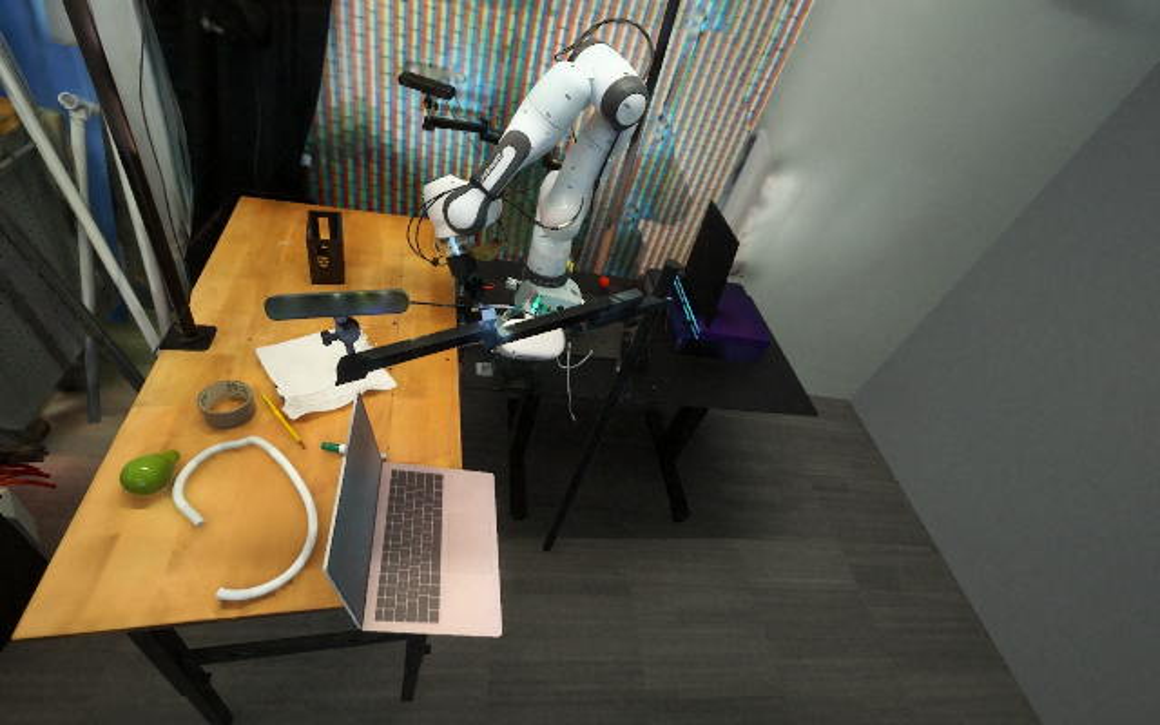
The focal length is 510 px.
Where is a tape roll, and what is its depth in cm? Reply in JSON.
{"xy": [209, 417], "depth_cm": 94.4}
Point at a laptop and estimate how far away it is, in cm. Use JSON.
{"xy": [392, 564], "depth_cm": 86.1}
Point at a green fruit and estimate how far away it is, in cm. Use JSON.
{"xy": [147, 483], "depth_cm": 82.2}
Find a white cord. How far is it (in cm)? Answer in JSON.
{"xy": [202, 457], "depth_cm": 90.9}
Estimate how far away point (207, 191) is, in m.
1.594
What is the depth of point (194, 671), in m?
1.049
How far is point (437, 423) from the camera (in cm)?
110.4
